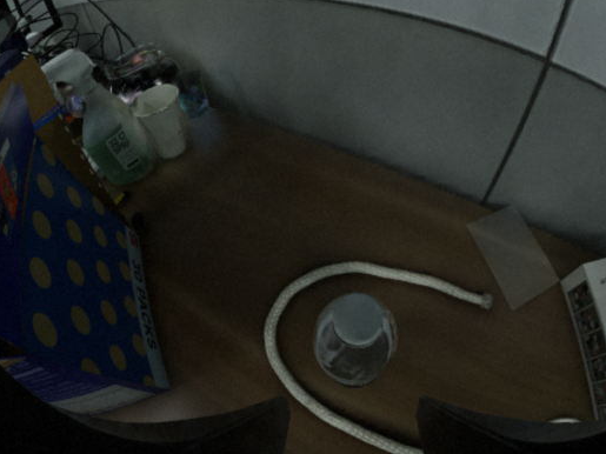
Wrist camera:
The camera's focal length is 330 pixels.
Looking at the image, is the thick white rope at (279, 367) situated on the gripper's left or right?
left

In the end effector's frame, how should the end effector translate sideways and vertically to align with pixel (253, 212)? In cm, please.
left 14.1 / down 4.8

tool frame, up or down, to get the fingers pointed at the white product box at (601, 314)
down

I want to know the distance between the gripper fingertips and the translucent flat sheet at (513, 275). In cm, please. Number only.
35.9

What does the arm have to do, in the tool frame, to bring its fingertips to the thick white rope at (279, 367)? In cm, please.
left 8.0 / down 16.7 / forward 17.8

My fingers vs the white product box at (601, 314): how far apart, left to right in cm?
right 29.3

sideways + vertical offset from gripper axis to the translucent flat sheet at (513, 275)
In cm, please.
right 21.1 / down 10.9

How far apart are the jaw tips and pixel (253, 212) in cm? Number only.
38.3

